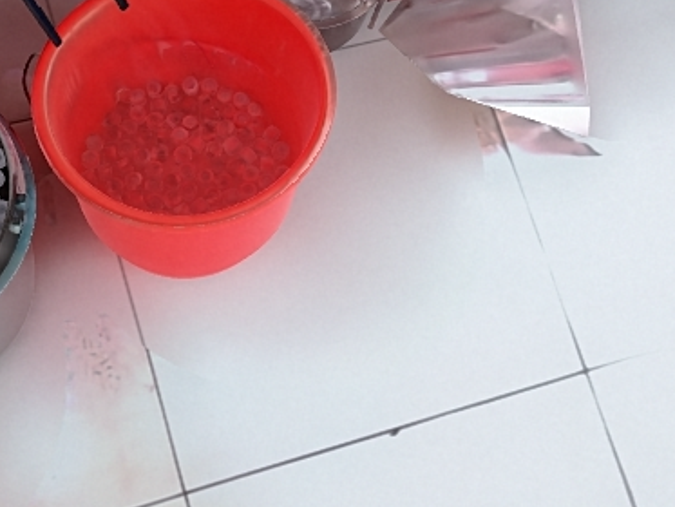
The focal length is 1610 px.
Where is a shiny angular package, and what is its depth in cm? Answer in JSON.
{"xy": [527, 42], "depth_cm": 247.9}
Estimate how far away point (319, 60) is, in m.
2.175
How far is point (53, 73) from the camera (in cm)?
209.9
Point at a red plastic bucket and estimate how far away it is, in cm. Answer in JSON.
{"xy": [160, 134], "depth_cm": 226.4}
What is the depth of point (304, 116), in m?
2.272
